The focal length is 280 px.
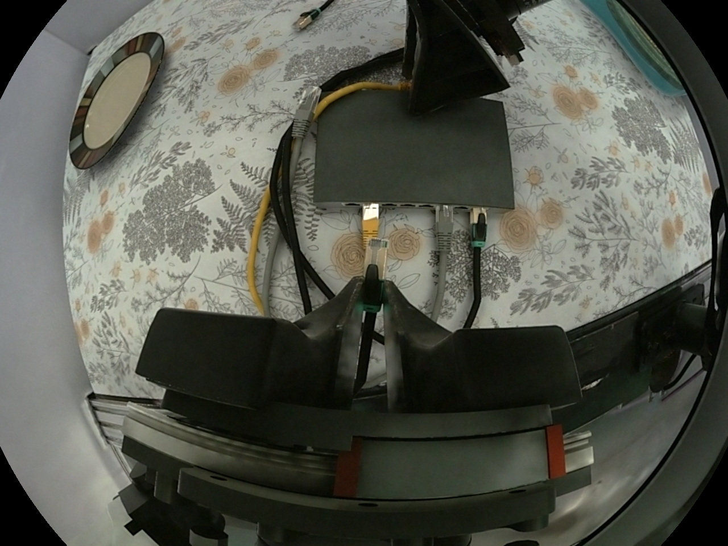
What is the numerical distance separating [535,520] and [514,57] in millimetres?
203

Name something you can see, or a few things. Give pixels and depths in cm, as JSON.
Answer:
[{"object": "inner black ethernet cable", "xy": [284, 166], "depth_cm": 19.6}, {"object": "grey plug", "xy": [442, 217], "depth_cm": 20.5}, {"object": "grey ethernet cable", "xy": [267, 305], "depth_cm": 22.1}, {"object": "black cable plug", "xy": [373, 263], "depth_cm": 14.4}, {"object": "brown rimmed plate", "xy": [132, 58], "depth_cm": 22.2}]

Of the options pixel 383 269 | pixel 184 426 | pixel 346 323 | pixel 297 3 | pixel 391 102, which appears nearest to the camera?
pixel 184 426

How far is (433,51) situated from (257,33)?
0.790ft

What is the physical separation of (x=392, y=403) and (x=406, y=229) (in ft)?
0.50

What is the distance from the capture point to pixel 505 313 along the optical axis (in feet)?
0.73

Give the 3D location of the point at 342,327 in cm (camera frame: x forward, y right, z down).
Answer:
(8.0, -0.6, 1.6)

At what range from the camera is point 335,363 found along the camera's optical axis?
73mm

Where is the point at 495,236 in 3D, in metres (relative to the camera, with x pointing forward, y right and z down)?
(0.219, 0.113, -0.032)

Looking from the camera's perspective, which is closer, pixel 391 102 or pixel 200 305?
pixel 391 102

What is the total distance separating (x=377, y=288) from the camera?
0.474 ft

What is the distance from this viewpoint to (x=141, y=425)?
0.03 meters

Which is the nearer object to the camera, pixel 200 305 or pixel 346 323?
pixel 346 323

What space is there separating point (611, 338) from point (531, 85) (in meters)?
0.29

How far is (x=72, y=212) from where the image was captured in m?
0.25

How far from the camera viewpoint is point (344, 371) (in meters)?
0.09

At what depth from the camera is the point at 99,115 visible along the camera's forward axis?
0.24m

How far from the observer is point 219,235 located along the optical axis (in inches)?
9.25
